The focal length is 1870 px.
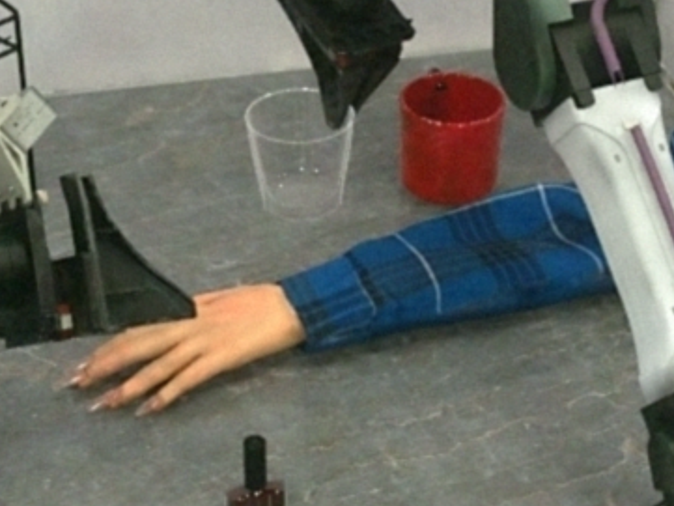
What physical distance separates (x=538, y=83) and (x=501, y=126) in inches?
15.40

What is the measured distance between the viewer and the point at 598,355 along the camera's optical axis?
140.8 cm

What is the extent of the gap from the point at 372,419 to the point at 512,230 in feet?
0.672

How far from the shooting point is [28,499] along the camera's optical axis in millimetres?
1279

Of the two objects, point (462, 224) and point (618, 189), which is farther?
point (462, 224)

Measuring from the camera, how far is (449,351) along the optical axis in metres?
1.412

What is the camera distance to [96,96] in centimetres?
172.5

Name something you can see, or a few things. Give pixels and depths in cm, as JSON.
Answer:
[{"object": "clear glass", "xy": [320, 157], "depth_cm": 148.7}, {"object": "red mug", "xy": [456, 133], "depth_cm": 152.3}]

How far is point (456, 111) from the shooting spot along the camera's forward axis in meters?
1.606

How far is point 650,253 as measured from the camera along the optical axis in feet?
3.734

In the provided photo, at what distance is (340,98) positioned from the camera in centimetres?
149.5

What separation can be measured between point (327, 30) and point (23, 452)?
1.289ft

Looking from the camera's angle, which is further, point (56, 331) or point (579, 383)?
point (579, 383)

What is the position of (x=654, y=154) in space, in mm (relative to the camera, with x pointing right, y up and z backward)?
(198, 62, -1157)

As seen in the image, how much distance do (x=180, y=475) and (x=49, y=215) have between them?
0.344 m

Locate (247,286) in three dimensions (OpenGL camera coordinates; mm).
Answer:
(-66, -25, -1418)

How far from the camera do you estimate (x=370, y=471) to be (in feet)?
4.265
